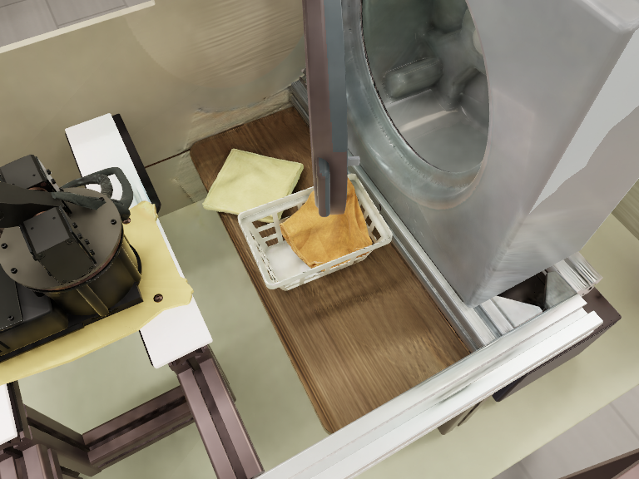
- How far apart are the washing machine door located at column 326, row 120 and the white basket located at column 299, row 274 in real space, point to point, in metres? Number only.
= 0.21
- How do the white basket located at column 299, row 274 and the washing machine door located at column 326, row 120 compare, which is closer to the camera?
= washing machine door
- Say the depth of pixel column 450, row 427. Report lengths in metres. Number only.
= 0.61
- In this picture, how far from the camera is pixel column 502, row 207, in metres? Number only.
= 0.42
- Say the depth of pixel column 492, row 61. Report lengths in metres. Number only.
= 0.36
